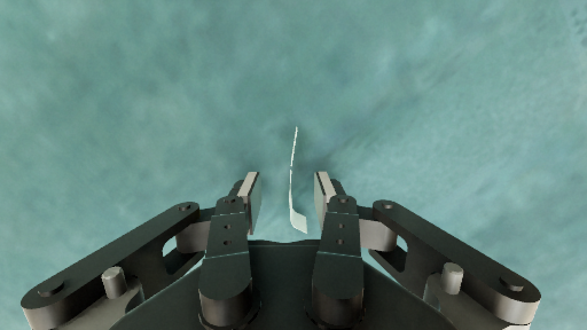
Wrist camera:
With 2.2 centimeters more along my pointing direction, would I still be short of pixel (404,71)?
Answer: Nope
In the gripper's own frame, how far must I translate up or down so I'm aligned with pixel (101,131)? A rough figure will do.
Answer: 0.03 meters up
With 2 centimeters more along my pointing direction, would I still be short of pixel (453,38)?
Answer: Nope
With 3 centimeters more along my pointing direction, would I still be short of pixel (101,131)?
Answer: Nope
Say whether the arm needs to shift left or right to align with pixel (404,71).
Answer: Right
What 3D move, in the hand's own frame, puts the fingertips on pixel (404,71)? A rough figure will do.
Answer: 0.07 meters right, 0.07 meters up, 0.01 meters forward
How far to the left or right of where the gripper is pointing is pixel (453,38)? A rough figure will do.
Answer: 0.09 meters right
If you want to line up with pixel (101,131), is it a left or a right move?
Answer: Left
